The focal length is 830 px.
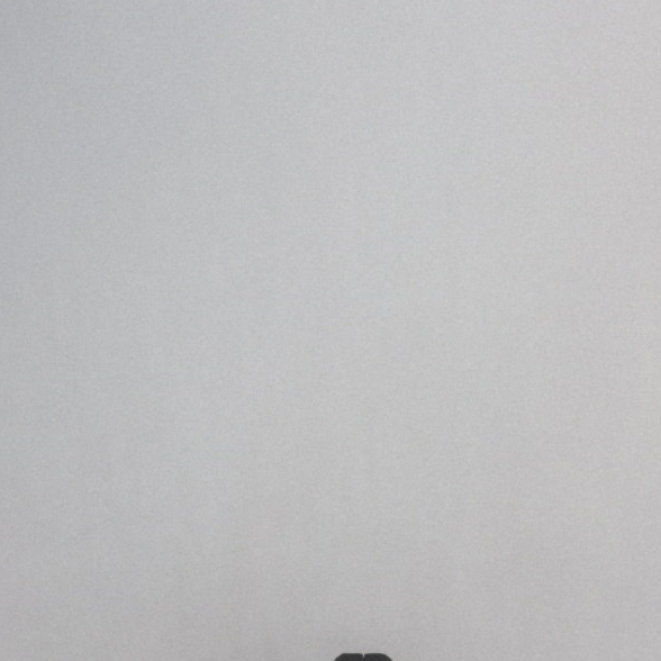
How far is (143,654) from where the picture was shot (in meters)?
0.149

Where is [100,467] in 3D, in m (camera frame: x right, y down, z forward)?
(-0.039, 0.023, 0.142)

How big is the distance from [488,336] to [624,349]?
0.073 feet

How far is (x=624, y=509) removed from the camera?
141 millimetres

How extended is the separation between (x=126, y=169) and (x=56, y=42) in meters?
0.021

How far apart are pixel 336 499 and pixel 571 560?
0.042 m

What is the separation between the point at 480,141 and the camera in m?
0.129

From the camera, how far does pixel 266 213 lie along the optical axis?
0.132 meters

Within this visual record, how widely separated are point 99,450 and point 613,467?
87mm

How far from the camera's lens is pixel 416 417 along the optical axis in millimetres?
139

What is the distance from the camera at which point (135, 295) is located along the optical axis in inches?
5.33

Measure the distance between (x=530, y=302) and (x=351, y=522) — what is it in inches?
1.89

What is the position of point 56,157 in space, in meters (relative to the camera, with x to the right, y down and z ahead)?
(-0.043, -0.027, 0.131)

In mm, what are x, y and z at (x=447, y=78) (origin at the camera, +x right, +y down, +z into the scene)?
(18, -39, 127)

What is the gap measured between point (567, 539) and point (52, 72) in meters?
0.114

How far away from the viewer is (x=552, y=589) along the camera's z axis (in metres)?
0.145

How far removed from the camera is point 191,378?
138mm

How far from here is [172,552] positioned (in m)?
0.145
